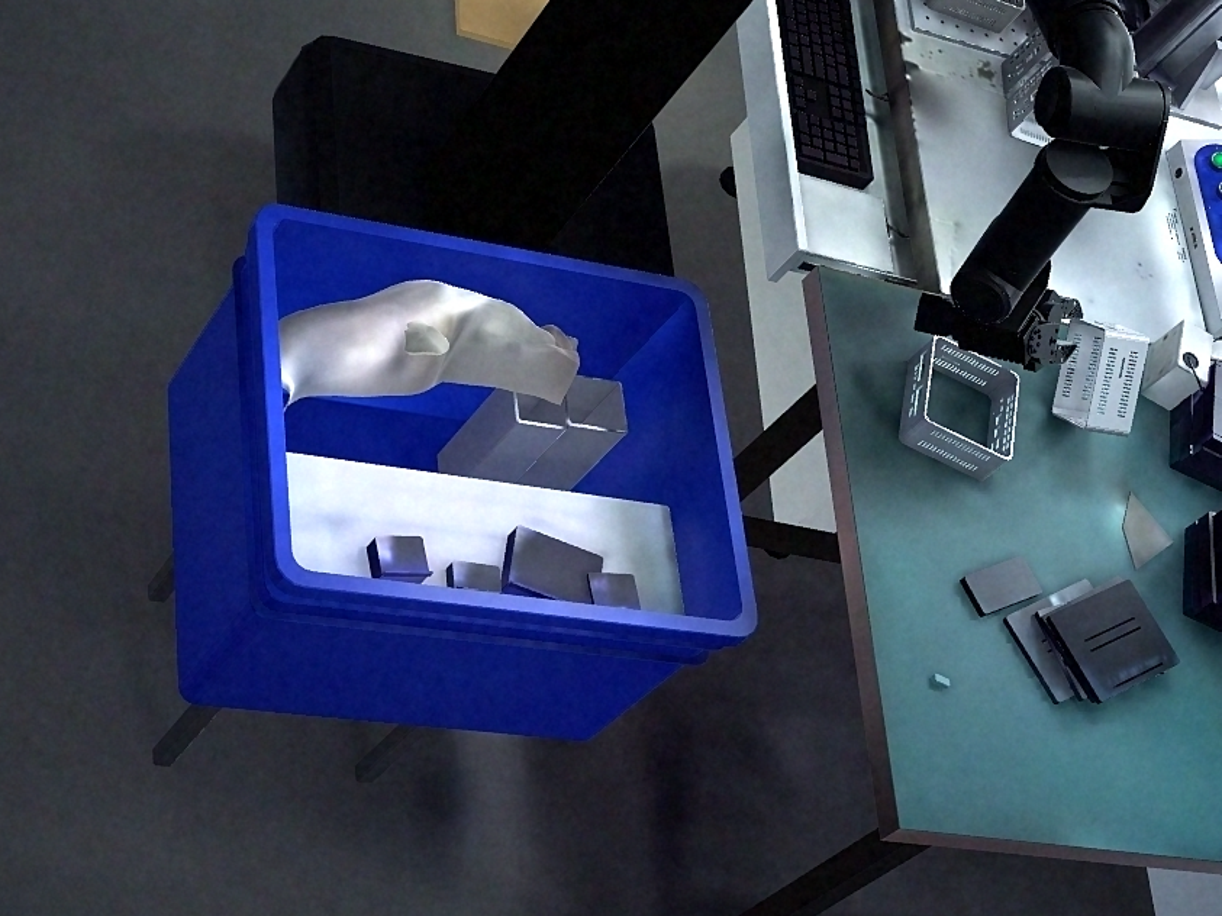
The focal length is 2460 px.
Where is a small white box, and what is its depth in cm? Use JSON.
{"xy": [1164, 379], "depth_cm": 323.4}
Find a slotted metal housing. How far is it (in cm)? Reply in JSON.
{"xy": [1090, 422], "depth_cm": 304.1}
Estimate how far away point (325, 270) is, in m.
2.986
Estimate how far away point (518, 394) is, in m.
3.168
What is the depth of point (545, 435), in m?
3.115
